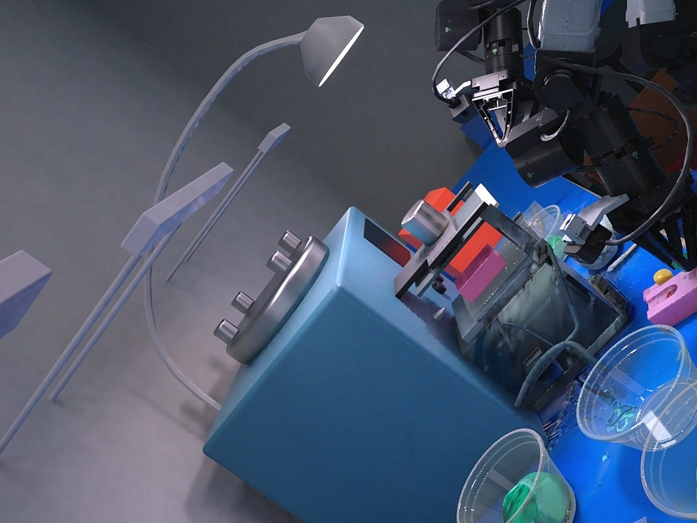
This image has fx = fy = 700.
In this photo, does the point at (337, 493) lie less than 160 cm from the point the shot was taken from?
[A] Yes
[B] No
A

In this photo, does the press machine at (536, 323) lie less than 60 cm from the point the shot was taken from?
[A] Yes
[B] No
B

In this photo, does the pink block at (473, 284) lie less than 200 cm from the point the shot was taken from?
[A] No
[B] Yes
B

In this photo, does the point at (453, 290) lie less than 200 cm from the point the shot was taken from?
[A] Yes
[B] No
A

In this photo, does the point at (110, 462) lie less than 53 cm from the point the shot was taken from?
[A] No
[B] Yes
A

